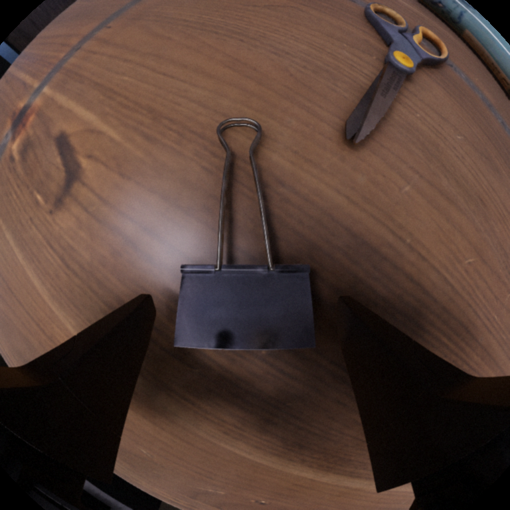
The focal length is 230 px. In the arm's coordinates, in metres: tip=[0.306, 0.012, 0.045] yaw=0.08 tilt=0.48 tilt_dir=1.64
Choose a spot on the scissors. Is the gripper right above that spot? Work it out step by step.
Scissors: pixel (363, 123)
Where the gripper would land: (244, 304)
Error right in the picture ~ 0.058 m
Error up in the picture ~ 0.085 m
Picture right, in the arm's axes = (cos(yaw), sin(yaw)) = (cos(0.08), sin(0.08)) = (0.997, 0.080)
Picture up, in the arm's axes = (-sin(yaw), cos(yaw)) = (-0.080, 0.997)
Move = error right * picture right + error up * picture up = 0.058 * (0.997, 0.080) + 0.085 * (-0.080, 0.997) = (0.051, 0.089) m
New position = tip + move = (0.306, 0.012) + (0.051, 0.089) = (0.357, 0.101) m
Length of the move = sqrt(0.051**2 + 0.089**2) = 0.103 m
Lined up (within 0.02 m)? 0.103 >= 0.02, so no
